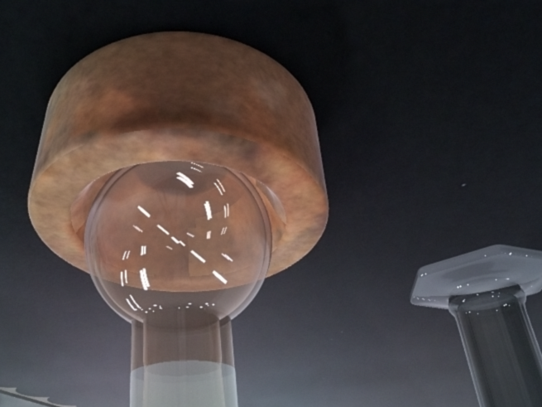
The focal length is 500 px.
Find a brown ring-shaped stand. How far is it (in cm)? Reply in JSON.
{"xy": [189, 114], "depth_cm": 10.2}
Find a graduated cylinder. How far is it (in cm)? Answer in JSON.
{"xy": [492, 292], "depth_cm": 20.6}
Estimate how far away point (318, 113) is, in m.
0.140
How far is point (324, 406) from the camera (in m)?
0.445
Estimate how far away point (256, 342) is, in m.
0.303
